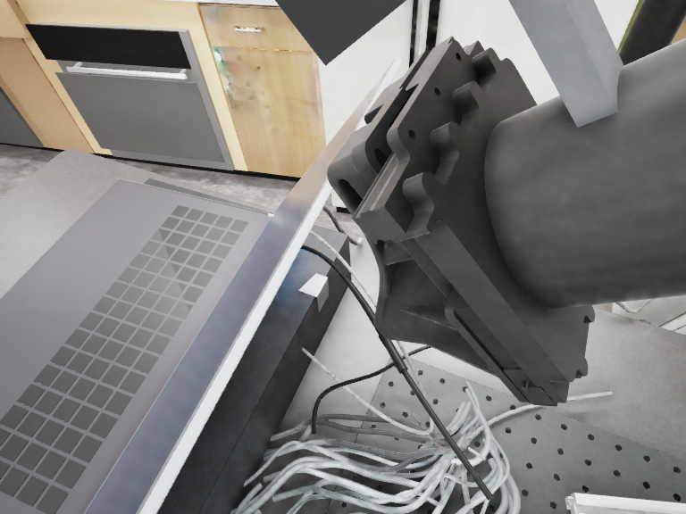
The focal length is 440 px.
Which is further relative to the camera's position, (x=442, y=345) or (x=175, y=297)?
(x=175, y=297)

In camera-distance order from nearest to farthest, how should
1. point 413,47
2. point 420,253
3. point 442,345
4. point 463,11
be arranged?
1. point 420,253
2. point 442,345
3. point 463,11
4. point 413,47

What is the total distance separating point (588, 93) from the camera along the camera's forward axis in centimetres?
9.1

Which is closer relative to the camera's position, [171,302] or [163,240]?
[171,302]

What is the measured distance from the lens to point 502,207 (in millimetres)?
108

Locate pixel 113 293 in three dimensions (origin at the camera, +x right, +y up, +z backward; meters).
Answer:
(-0.226, -0.036, -0.437)

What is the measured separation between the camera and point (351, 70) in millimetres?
1411

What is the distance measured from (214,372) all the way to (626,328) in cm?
53.2

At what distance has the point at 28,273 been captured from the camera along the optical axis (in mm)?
459

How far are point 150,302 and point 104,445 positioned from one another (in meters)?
0.133

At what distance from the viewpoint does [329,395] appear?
499mm

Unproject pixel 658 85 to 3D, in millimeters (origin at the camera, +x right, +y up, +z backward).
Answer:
(62, 34, -87)

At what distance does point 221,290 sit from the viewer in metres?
0.433

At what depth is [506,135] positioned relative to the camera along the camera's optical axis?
11.4 cm

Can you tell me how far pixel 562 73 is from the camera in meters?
0.091

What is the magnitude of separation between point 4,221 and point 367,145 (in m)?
0.805

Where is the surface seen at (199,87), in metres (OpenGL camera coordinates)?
(-0.572, 0.676, -1.767)

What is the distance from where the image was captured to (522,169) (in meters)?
0.105

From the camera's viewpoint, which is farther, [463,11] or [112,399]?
[463,11]

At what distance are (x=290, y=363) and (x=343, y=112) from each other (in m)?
1.249

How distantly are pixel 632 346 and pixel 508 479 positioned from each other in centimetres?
23.9

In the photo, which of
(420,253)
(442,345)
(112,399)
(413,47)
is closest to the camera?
(420,253)

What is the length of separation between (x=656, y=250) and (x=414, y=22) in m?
1.325
